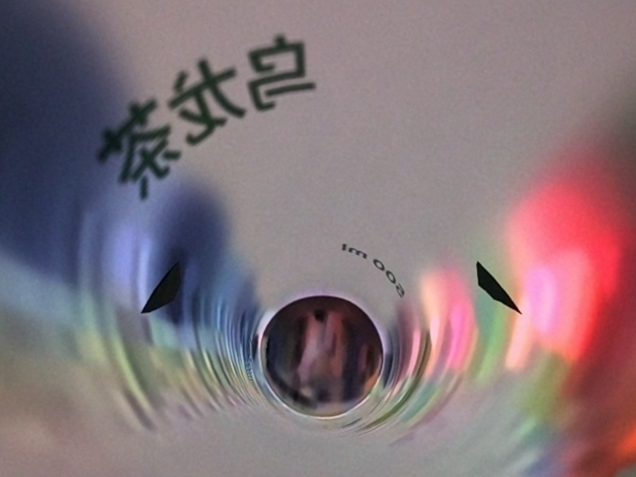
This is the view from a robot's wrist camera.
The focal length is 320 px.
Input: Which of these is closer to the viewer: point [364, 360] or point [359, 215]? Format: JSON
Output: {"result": "point [359, 215]"}
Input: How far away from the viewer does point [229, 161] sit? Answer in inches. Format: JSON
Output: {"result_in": 2.6}
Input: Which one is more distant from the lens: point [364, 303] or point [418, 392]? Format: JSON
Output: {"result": "point [364, 303]"}
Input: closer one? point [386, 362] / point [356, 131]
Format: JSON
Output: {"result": "point [356, 131]"}
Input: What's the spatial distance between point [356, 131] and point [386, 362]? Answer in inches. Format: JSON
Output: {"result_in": 5.0}
